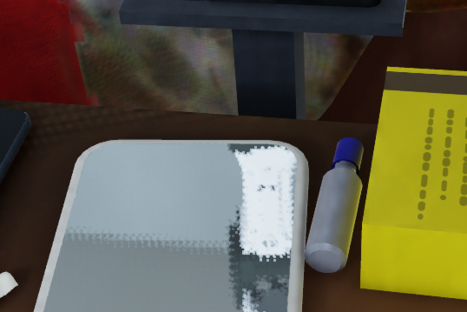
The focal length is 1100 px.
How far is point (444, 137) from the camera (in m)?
0.668
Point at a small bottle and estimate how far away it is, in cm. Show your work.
Pixel: (329, 221)
Endpoints: (314, 211), (354, 221)
Size in the image = sqrt((354 - 314)**2 + (221 - 211)**2) = 41 px
True size ~ 2.5 cm
Depth = focal length * true size / size in the image = 1100 * 2.5 / 41 = 67.1 cm
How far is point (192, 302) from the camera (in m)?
0.641
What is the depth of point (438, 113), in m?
0.685
